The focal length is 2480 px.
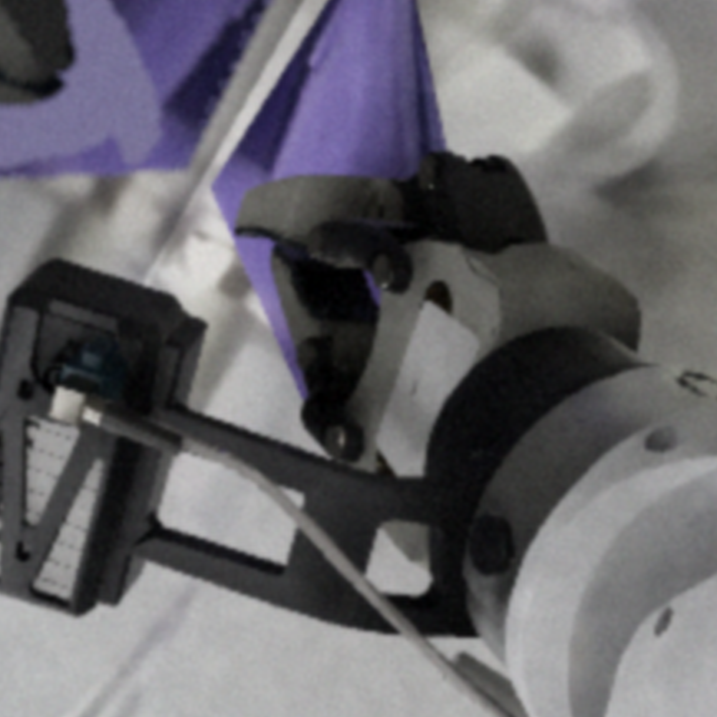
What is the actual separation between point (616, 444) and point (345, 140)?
20.0cm

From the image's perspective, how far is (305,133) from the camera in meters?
0.662

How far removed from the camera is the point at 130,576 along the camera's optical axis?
0.523 m

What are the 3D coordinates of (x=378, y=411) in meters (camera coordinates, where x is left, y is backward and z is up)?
(-0.005, -0.572, -0.012)

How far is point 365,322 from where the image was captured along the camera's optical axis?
0.616 m

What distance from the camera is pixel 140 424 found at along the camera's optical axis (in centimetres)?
47.6

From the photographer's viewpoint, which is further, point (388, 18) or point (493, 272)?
point (388, 18)

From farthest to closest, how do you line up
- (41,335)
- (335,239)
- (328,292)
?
(328,292) → (335,239) → (41,335)

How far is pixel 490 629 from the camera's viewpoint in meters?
0.498

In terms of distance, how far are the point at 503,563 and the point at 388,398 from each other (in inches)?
3.57

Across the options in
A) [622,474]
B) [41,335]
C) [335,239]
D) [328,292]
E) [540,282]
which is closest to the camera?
[622,474]

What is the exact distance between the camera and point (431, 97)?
650mm

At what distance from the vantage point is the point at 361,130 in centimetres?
65.7

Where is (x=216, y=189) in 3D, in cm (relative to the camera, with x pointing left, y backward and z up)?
(3.8, -67.1, 4.6)

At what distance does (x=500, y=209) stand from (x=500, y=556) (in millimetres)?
106

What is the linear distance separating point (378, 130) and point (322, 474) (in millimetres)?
176

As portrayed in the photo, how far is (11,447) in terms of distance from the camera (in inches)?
19.88

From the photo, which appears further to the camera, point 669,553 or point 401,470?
point 401,470

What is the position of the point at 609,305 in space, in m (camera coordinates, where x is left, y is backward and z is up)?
(-0.055, -0.543, 0.012)

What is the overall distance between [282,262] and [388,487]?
0.140m

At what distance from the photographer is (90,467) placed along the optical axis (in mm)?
504

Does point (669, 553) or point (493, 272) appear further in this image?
point (493, 272)

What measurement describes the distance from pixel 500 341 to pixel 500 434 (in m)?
0.025
